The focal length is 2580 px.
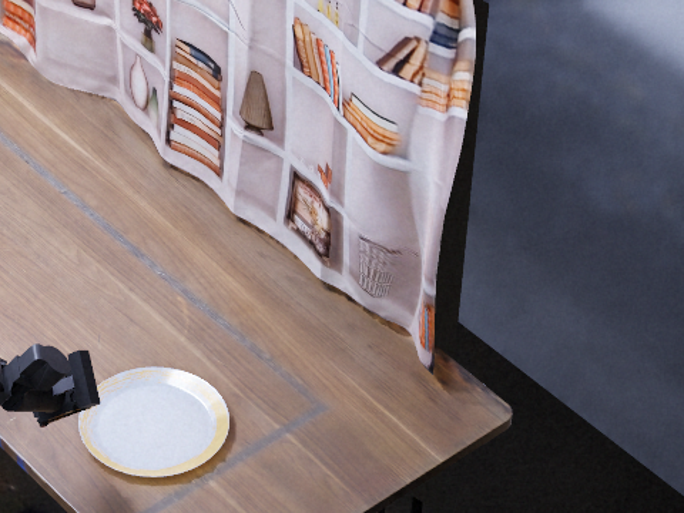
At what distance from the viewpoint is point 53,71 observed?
5.13 m

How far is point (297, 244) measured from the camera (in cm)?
477.8

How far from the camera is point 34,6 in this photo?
5.09m

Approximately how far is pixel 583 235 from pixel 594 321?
20.9cm

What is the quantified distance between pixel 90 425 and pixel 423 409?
0.58 m

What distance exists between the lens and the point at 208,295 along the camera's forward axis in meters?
4.73

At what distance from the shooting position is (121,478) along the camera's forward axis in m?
4.39

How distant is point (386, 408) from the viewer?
454.3cm

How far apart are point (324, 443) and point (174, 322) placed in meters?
0.40

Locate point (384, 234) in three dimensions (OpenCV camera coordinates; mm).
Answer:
(74, -39, 4544)

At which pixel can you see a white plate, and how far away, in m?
(166,418), 4.498 m

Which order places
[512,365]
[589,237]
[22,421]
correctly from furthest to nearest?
[512,365]
[589,237]
[22,421]

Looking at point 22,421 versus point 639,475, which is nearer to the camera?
point 22,421

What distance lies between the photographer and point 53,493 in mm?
4375

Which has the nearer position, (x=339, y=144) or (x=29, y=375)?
(x=29, y=375)

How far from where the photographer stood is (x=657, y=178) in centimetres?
522.3

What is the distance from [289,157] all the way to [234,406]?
485mm

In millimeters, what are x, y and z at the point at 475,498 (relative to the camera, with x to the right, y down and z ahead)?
(287, 520, 5561)
